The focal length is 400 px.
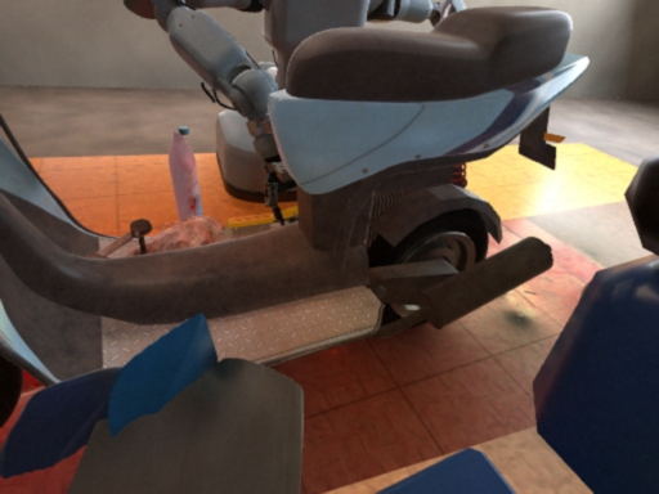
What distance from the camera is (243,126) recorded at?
1.570 m

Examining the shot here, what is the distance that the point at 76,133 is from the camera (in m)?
2.041

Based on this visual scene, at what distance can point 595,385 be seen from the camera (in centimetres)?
36.5

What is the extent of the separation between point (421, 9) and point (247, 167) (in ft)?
2.626

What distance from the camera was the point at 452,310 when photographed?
0.837 meters

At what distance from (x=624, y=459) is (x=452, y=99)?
52.9 centimetres

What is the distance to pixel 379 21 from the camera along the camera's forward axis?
1.304 meters

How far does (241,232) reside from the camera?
936 mm

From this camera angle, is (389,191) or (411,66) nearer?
(411,66)

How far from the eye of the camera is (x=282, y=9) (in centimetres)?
114.2

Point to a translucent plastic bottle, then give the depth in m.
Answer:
(188, 180), 1.312 m

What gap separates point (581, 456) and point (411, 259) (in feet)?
1.901

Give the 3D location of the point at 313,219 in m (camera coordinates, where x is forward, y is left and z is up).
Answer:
(0.730, 0.029, 0.050)

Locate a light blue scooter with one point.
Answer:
(326, 121)

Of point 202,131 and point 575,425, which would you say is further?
point 202,131

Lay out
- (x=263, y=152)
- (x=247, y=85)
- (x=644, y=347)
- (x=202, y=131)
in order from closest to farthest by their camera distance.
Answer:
1. (x=644, y=347)
2. (x=247, y=85)
3. (x=263, y=152)
4. (x=202, y=131)

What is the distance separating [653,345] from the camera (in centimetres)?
31.6

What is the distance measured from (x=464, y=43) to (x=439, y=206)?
31.6cm

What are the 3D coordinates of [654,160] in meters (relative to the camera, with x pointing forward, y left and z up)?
(0.318, -0.257, 0.069)
